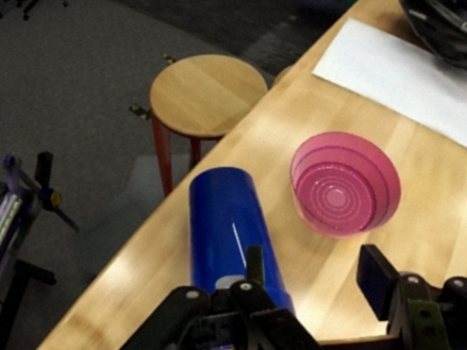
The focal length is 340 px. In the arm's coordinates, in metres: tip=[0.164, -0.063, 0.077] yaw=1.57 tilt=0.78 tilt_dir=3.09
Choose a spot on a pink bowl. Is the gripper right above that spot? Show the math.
Pink bowl: at (342, 176)
Spot straight below the gripper: (282, 298)
Error right in the picture: about 0.089 m
Error up in the picture: about 0.156 m
Picture right, in the arm's axes = (cos(yaw), sin(yaw)) = (cos(1.57), sin(1.57)) = (0.001, 1.000)
Picture up, in the arm's axes = (-sin(yaw), cos(yaw)) = (-1.000, 0.001)
Move = error right * picture right + error up * picture up = 0.089 * (0.001, 1.000) + 0.156 * (-1.000, 0.001) = (-0.156, 0.089) m
New position = tip + move = (0.164, -0.063) + (-0.156, 0.089) = (0.008, 0.026) m
Distance to move = sqrt((-0.156)^2 + 0.089^2) = 0.180 m
Lined up (within 0.02 m)? 0.180 >= 0.02, so no
